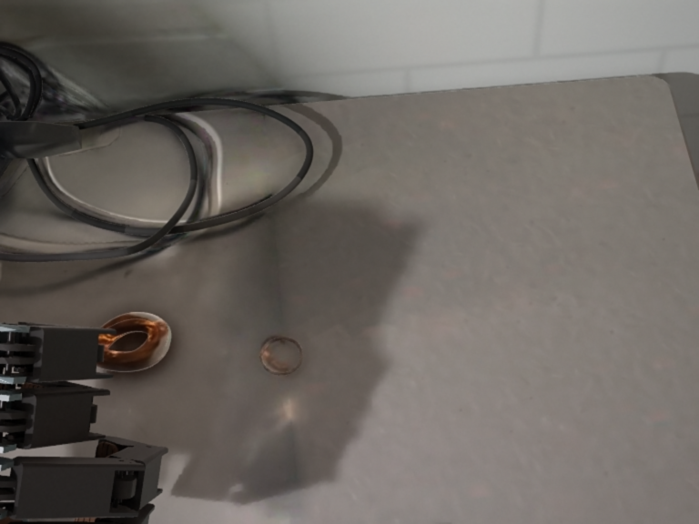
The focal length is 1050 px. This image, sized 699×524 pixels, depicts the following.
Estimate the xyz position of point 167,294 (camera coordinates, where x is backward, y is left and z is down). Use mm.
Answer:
(-601, 104, 18)

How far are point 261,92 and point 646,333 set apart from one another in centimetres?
30.6

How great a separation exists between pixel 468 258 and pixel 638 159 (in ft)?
0.410

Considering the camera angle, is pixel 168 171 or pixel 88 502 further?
pixel 168 171

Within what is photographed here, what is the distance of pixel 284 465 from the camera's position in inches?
21.20

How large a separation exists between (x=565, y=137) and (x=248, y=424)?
26.2cm

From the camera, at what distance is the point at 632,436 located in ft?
1.752

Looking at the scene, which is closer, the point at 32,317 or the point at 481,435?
the point at 481,435

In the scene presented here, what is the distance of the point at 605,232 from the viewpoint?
0.604 m

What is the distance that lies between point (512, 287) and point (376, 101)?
161mm

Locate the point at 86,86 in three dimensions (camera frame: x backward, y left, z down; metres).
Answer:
(-0.703, 0.176, -0.117)

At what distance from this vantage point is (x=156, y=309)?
0.596m

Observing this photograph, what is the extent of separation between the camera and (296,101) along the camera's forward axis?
723 mm

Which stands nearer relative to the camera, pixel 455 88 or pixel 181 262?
pixel 181 262

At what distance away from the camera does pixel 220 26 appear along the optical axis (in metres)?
0.663

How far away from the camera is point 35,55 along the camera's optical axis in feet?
2.223

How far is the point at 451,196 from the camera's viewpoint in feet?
2.051
